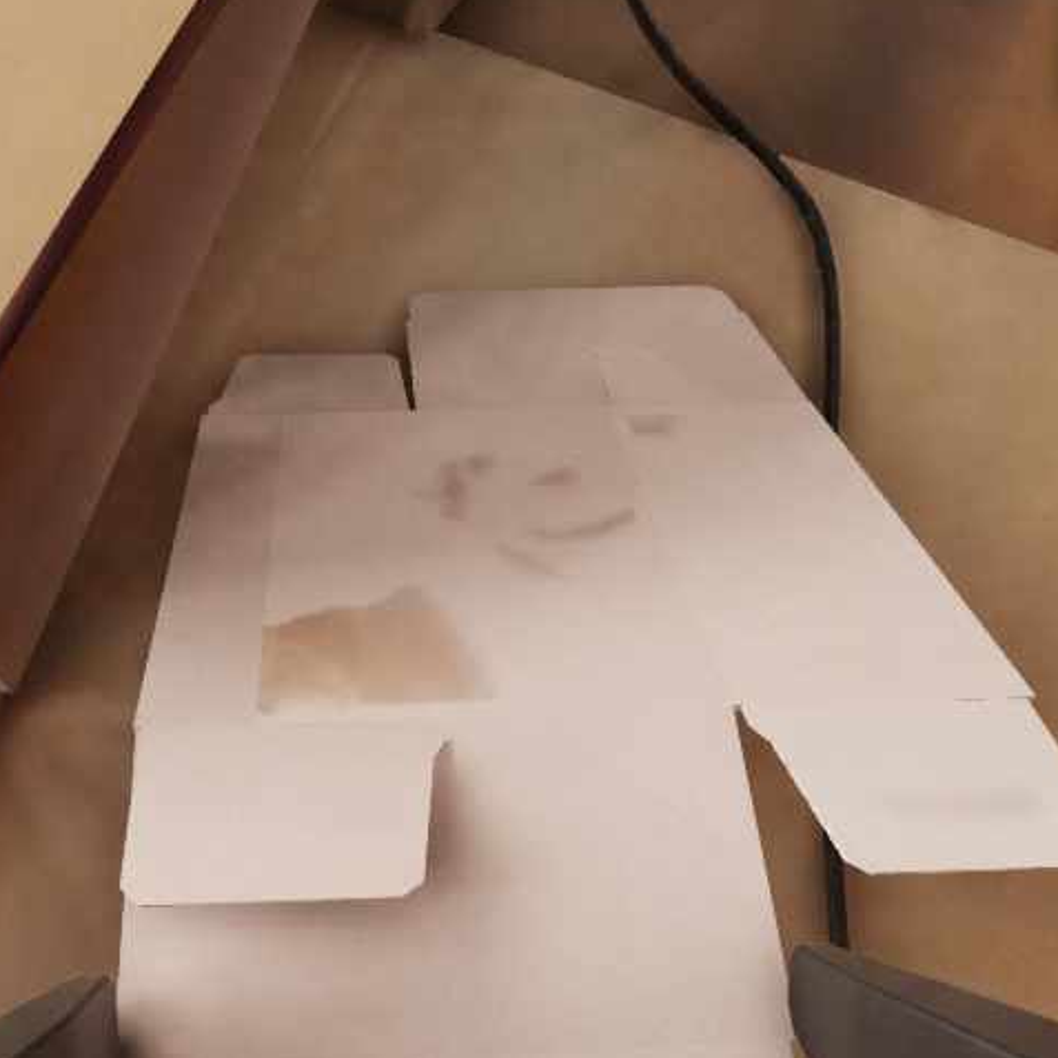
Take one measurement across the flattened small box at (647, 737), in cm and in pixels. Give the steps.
Physical span ≈ 12.2 cm
Opposite edges: (133, 769), (1037, 714)
Span in pixels = sqrt((1037 - 133)^2 + (769 - 714)^2) = 906 px
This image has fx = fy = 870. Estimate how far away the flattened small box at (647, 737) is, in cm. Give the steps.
Distance = focal length * physical span / span in pixels = 870 * 12.2 / 906 = 11.7 cm
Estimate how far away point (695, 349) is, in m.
0.197
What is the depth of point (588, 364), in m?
0.192
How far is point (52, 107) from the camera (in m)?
0.177
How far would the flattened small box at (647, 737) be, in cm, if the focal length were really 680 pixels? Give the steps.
Distance = focal length * physical span / span in pixels = 680 * 12.2 / 906 = 9.2 cm
